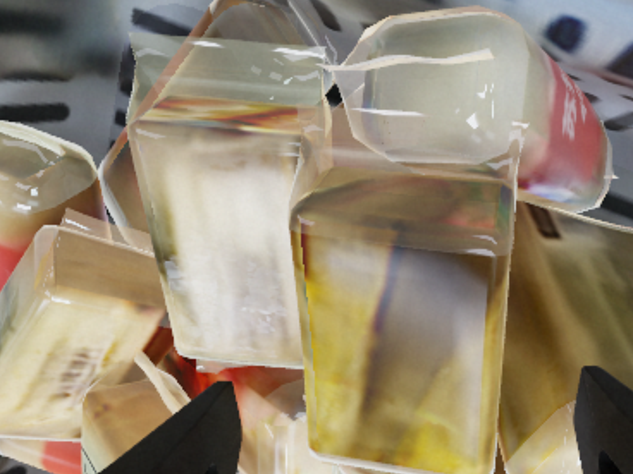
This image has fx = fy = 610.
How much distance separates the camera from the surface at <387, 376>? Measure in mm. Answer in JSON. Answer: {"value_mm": 129}
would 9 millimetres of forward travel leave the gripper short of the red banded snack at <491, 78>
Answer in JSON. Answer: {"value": true}
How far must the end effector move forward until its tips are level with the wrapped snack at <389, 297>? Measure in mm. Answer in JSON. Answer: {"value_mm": 14}
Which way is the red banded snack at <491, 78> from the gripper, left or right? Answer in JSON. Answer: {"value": "right"}
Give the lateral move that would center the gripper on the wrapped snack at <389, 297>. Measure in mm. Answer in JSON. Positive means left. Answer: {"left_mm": 3}
